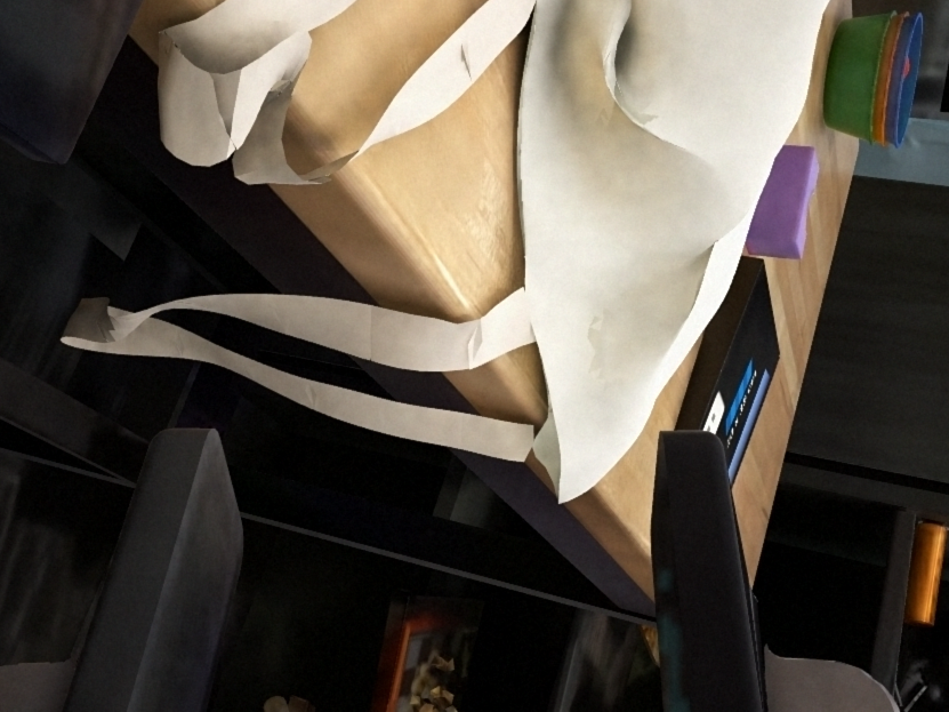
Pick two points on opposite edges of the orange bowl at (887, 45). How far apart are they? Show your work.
Physical size ≈ 11.1 cm
Edges: (877, 141), (897, 15)
Apparent size = √((897 - 877)² + (141 - 15)²) = 128 px
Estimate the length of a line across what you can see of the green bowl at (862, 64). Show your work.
Physical size ≈ 10.5 cm
Edges: (847, 134), (864, 16)
Apparent size = √((864 - 847)² + (134 - 16)²) = 119 px
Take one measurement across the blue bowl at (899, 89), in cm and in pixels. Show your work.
Physical size ≈ 11.3 cm
Edges: (892, 143), (913, 14)
Apparent size = √((913 - 892)² + (143 - 14)²) = 131 px
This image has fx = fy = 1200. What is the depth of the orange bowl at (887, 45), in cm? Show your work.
Distance = focal length · physical size / apparent size = 1200 · 11.1 / 128 = 104.1 cm
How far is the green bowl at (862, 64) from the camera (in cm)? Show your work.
Distance = focal length · physical size / apparent size = 1200 · 10.5 / 119 = 105.9 cm
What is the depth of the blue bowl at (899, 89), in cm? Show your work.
Distance = focal length · physical size / apparent size = 1200 · 11.3 / 131 = 103.5 cm
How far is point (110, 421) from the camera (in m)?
1.269
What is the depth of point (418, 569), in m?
1.616
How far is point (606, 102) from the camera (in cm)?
44.0
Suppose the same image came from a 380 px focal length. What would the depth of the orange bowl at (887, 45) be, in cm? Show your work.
Distance = focal length · physical size / apparent size = 380 · 11.1 / 128 = 33.0 cm
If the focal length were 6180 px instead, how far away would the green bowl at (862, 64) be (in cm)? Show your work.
Distance = focal length · physical size / apparent size = 6180 · 10.5 / 119 = 545.3 cm
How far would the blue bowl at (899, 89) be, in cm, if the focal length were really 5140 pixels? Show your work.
Distance = focal length · physical size / apparent size = 5140 · 11.3 / 131 = 443.4 cm
